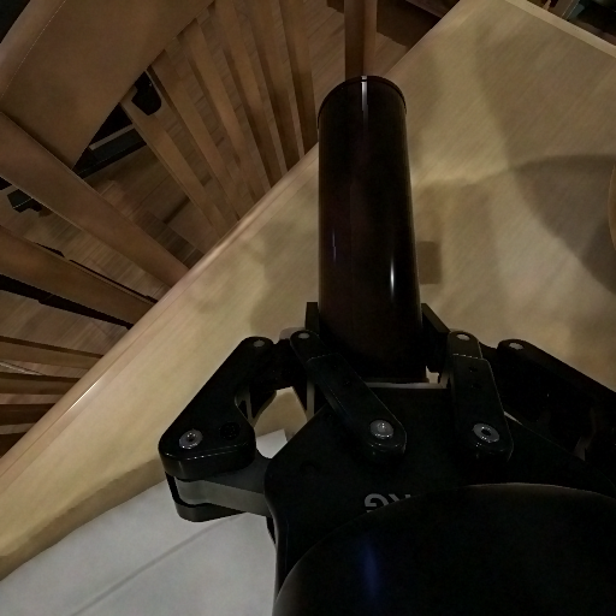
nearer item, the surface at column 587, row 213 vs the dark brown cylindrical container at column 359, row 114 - The dark brown cylindrical container at column 359, row 114.
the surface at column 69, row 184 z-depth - 225 mm.
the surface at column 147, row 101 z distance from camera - 262 mm.
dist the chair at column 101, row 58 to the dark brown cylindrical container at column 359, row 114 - 215 mm.
